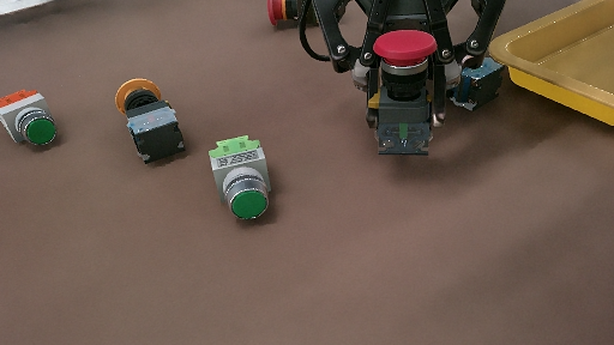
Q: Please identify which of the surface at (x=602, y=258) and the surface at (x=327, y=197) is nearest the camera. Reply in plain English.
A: Pretty sure it's the surface at (x=602, y=258).
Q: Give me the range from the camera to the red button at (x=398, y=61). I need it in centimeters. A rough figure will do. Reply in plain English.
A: Roughly 33 cm from the viewpoint.
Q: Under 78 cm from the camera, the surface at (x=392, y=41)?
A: Yes
